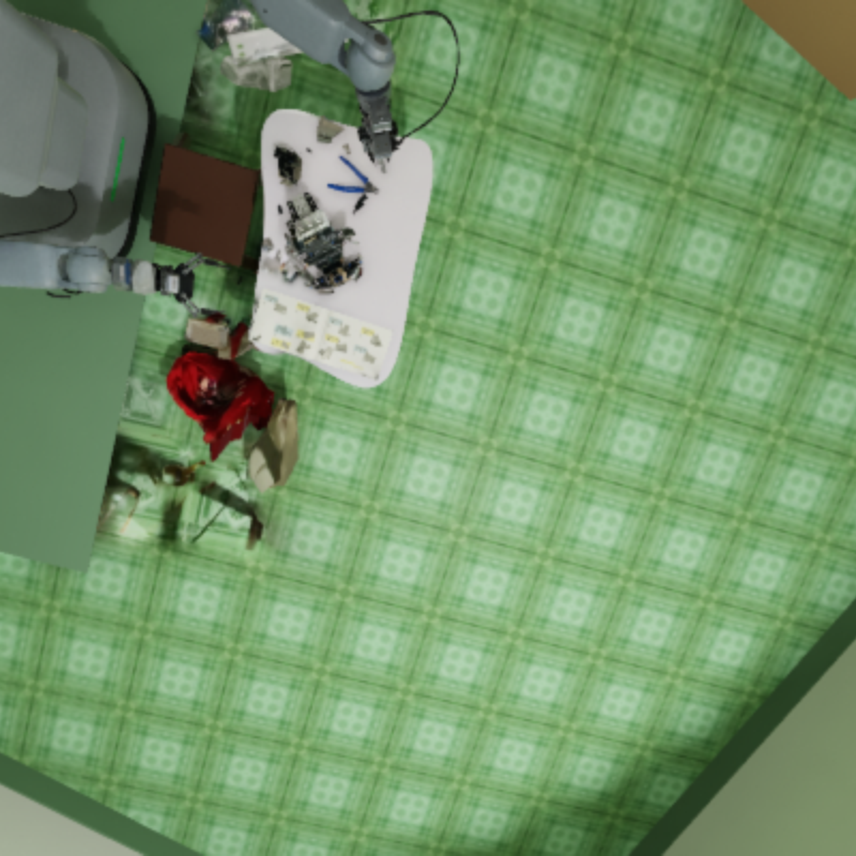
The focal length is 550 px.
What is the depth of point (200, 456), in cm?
177.5
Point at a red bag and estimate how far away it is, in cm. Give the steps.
Location: (232, 394)
Edges: (196, 353), (244, 429)
Apparent size = √((244 − 196)² + (429 − 353)²) = 90 px
Actual size ≈ 26.8 cm
Distance = focal length × actual size / apparent size = 550 × 26.8 / 90 = 163.8 cm
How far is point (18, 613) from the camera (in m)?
1.85
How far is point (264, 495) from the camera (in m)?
1.81
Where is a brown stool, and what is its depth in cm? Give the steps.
Location: (200, 200)
Edges: (156, 192), (254, 208)
Apparent size = √((254 − 156)² + (208 − 192)²) = 99 px
Actual size ≈ 26.2 cm
Distance = focal length × actual size / apparent size = 550 × 26.2 / 99 = 145.6 cm
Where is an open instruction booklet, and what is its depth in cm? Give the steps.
Location: (322, 341)
Edges: (257, 314), (385, 355)
Apparent size = √((385 − 257)² + (355 − 314)²) = 134 px
Actual size ≈ 35.2 cm
Distance = focal length × actual size / apparent size = 550 × 35.2 / 134 = 144.5 cm
